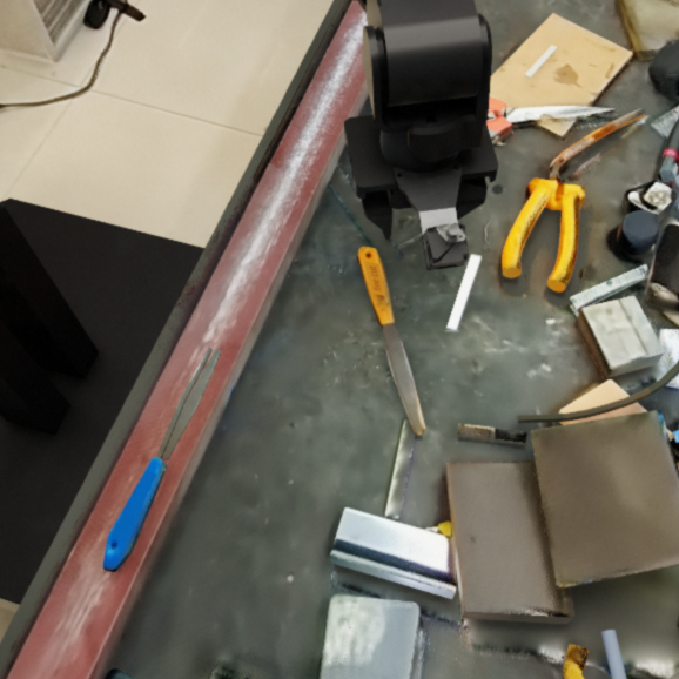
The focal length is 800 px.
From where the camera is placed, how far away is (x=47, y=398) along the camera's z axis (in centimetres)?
113.3

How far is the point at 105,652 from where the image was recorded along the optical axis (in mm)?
544

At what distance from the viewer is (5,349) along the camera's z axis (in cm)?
100.9

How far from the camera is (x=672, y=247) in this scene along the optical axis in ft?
2.214

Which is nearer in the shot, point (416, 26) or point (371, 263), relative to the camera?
point (416, 26)

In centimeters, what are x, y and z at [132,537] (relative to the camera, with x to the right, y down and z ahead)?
(-14.7, 14.0, 56.7)

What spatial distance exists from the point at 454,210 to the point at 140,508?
0.306 meters

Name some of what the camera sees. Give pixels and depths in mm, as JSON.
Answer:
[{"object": "silver metal bar", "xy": [395, 562], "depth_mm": 562}, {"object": "yellow handled file", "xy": [411, 402], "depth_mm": 638}, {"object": "brown sanding boards", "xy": [563, 506], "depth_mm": 553}]

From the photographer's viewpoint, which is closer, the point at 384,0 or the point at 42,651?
the point at 384,0

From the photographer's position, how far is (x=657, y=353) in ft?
2.082

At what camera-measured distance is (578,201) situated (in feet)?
2.343

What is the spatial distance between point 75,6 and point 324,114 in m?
1.451

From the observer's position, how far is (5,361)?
1.015 metres

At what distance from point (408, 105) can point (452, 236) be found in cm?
9.2

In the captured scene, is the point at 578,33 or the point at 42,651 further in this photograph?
the point at 578,33

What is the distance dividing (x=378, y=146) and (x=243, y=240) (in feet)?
0.581

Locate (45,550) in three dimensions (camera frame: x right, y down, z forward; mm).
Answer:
(-399, 287, 1094)

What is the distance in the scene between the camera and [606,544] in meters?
0.528
